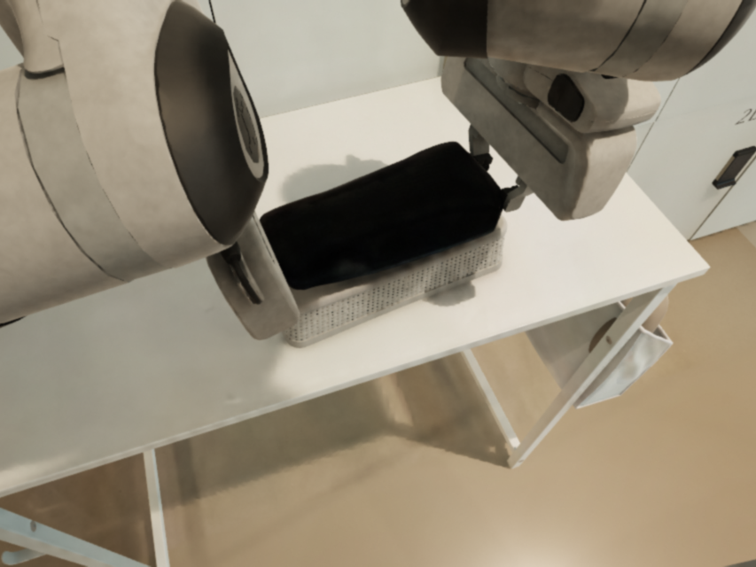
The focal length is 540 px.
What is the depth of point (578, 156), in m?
0.379
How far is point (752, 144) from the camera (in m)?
1.201
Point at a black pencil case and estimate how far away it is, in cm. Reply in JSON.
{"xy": [357, 232], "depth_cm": 45.2}
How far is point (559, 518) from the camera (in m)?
1.129
